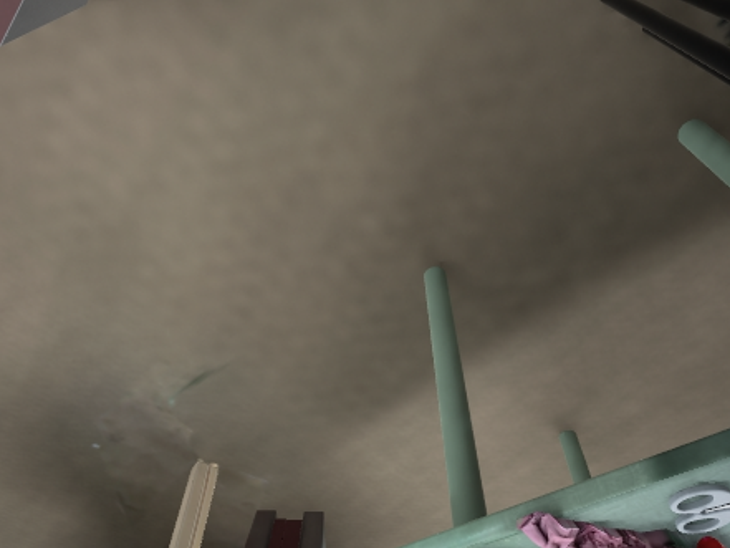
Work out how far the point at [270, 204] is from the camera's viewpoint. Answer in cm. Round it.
118 centimeters
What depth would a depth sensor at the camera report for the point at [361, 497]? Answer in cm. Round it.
183 centimeters
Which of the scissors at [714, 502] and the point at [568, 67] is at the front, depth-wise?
The scissors at [714, 502]
